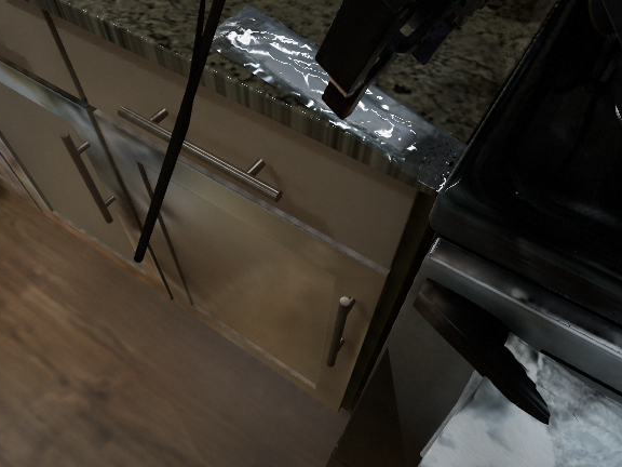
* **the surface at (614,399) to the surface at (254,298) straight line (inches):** 22.8
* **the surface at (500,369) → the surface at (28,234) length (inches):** 53.2
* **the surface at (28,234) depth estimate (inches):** 50.6
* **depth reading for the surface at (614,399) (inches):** 10.5
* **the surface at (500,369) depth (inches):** 10.1
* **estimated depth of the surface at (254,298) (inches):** 30.8
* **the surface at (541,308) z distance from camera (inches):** 10.0
